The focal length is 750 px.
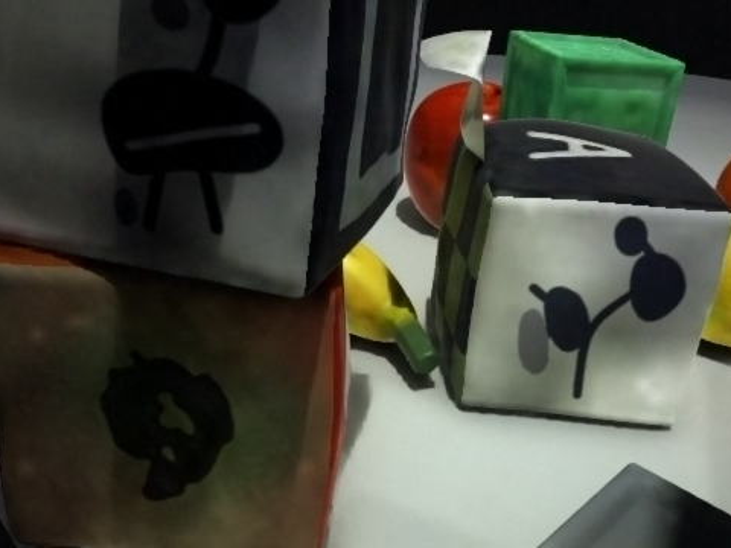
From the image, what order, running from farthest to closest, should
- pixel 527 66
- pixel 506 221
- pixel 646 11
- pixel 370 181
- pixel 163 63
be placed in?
1. pixel 646 11
2. pixel 527 66
3. pixel 506 221
4. pixel 370 181
5. pixel 163 63

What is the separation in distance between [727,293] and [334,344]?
188mm

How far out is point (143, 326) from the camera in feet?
0.524

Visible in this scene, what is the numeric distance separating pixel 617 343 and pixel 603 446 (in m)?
0.035

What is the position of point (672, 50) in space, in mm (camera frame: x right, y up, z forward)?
(416, 303, 999)

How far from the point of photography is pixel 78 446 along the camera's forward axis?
175 millimetres

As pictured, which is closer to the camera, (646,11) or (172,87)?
(172,87)

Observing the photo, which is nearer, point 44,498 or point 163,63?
point 163,63

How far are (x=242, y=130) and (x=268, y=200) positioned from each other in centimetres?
1.3

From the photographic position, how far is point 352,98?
13.6 cm

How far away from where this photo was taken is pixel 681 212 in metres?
0.220

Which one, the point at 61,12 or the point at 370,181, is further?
the point at 370,181

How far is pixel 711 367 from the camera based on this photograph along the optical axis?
0.291 m

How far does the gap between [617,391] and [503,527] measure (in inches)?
2.63

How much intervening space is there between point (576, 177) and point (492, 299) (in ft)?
0.149

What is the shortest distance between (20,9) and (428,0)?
3.329 feet

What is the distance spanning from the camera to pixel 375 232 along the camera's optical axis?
1.277 ft

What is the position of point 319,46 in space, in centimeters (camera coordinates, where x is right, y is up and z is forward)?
(-0.8, 3.7, 12.4)

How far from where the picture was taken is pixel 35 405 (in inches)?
6.67

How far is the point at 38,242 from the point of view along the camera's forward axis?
0.511ft

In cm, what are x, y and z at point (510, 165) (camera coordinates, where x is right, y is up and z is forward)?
(4.6, 3.4, 23.5)

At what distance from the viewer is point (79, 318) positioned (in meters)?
0.159

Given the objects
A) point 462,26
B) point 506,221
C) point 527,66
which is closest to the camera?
point 506,221
